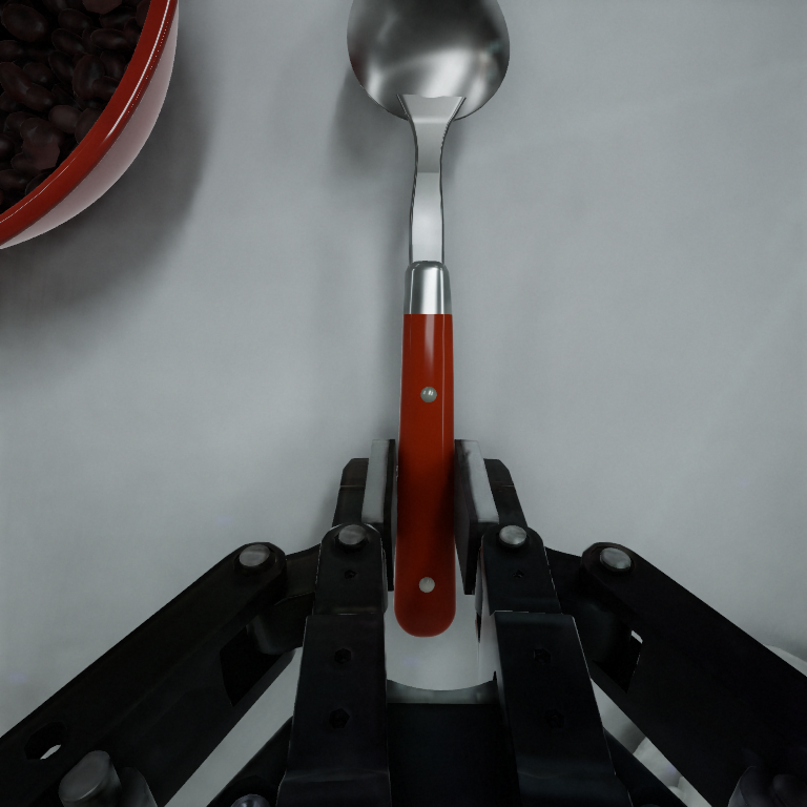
The bean at x=9, y=77: still ahead of the fingertips after they advance 0.77 in in the direction they face?

Yep

Before grasping the bean at x=9, y=77, does the gripper need to go left?

Yep

